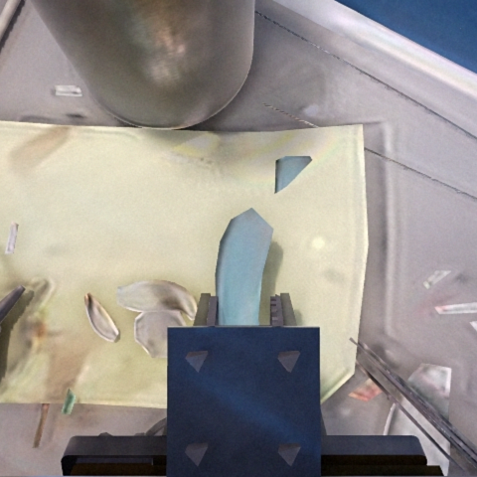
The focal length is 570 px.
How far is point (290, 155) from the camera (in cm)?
26.4
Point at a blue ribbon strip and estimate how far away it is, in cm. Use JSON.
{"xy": [242, 282], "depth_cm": 22.2}
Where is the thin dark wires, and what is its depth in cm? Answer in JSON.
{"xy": [371, 354], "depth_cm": 24.5}
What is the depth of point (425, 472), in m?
0.12
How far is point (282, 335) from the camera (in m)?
0.10
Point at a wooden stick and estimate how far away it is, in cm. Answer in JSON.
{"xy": [5, 14], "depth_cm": 27.3}
